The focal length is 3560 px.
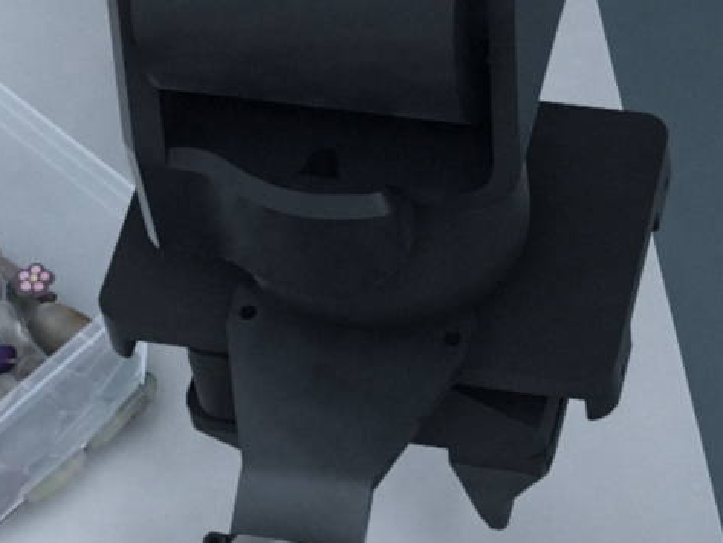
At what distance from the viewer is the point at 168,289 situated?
27.14 inches

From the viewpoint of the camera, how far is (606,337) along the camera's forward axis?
2.202ft

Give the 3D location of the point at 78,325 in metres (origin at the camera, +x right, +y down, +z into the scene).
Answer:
(-0.070, 0.013, 0.878)

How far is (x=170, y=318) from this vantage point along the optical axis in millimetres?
685

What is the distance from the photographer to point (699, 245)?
1.792 m

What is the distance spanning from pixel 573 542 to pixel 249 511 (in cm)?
19.0

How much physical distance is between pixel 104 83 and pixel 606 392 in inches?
11.59

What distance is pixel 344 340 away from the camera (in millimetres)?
674

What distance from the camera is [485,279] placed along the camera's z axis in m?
0.676

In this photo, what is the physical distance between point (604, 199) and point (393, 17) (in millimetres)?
103

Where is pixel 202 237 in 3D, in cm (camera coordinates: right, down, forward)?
(-3.0, -0.6, 66.3)

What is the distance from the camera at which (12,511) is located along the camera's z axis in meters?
0.854

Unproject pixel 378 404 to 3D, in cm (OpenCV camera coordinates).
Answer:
(0.3, 2.5, 66.4)

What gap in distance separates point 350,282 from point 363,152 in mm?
26

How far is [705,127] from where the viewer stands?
1.834 meters

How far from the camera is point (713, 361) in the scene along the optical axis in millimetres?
1751

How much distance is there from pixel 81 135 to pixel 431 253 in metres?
0.279
